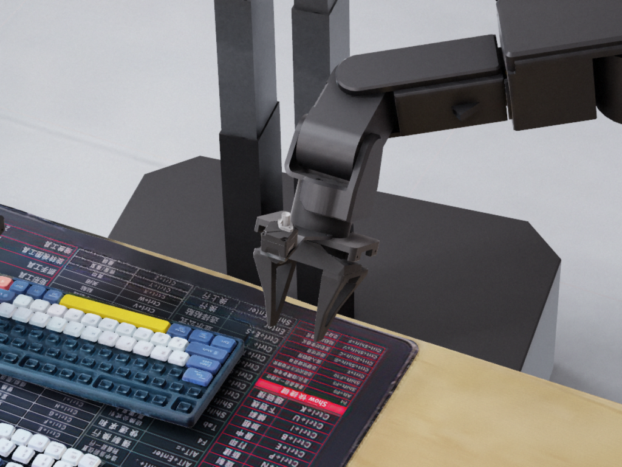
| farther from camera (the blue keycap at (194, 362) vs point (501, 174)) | point (501, 174) |
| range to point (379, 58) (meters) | 2.1 |
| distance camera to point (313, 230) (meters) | 2.1 |
